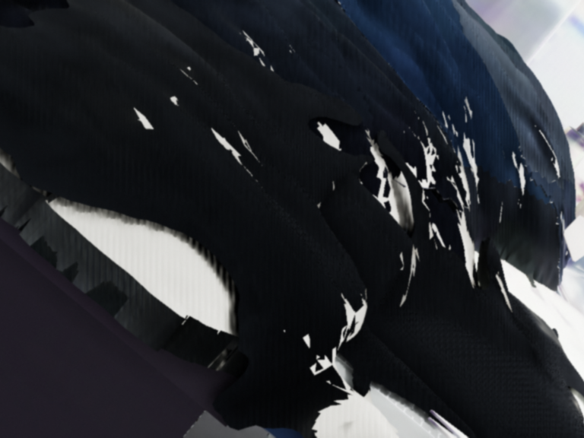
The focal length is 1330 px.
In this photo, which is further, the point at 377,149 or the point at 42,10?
the point at 377,149

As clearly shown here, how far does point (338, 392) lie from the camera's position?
573 mm

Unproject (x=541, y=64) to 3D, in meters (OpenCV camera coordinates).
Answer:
(0.296, -0.184, 1.586)

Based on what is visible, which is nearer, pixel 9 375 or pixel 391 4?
pixel 9 375

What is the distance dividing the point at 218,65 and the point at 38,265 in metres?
0.162

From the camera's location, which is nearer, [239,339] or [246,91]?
[239,339]

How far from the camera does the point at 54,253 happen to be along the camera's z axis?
53.6cm

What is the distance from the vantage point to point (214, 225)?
1.863 ft

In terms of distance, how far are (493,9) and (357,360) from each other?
1.000m

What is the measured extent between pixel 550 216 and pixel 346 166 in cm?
42.2

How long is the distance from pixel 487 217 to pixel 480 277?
119mm

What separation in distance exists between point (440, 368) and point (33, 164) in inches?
9.56

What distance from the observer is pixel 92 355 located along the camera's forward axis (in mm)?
734

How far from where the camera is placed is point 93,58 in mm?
596

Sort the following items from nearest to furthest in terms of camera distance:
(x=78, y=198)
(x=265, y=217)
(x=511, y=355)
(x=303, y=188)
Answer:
1. (x=78, y=198)
2. (x=265, y=217)
3. (x=303, y=188)
4. (x=511, y=355)

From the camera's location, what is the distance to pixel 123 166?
0.555m

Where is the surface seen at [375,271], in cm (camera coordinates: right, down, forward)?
(4.2, 2.6, 67.2)

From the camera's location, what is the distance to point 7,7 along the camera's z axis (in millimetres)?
622

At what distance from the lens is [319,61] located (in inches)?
29.68

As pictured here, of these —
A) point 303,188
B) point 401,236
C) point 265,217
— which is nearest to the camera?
point 265,217

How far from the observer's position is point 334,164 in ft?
2.296

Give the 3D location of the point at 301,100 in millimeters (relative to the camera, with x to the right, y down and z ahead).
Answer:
(5, -63, 708)

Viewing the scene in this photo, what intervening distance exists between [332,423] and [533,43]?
1.053m
